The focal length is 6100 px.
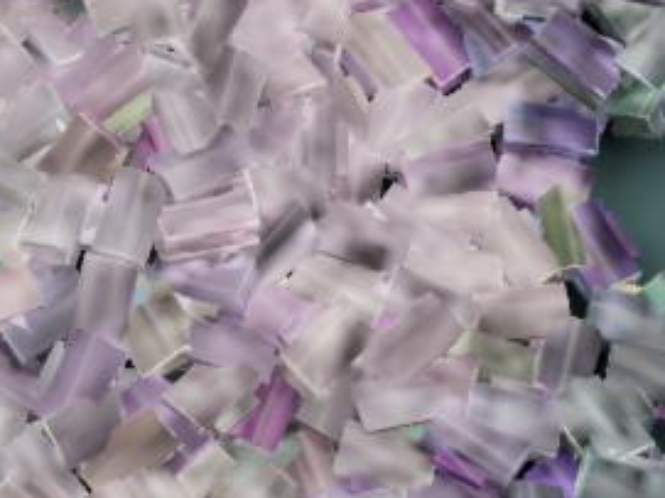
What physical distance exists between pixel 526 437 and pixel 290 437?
0.073 feet

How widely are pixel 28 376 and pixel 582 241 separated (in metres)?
0.06

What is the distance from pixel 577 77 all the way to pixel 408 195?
0.068ft

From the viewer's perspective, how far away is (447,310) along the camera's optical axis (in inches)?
22.92

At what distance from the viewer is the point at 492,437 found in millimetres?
578

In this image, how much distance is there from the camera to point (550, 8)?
1.970ft

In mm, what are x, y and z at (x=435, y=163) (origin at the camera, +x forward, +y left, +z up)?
(593, -10, 8)

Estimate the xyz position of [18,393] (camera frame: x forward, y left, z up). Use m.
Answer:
(0.575, 0.030, -0.014)

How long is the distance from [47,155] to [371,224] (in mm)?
32

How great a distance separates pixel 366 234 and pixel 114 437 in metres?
0.03

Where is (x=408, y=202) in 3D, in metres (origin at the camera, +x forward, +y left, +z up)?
(0.591, -0.007, 0.005)

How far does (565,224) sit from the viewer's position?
1.942 ft

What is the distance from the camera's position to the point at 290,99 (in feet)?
1.93

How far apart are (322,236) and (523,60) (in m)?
0.03

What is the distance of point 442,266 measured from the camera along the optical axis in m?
0.59

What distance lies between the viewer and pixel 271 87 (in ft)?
1.93

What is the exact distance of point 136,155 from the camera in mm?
581

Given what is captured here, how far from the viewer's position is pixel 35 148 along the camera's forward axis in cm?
58.0
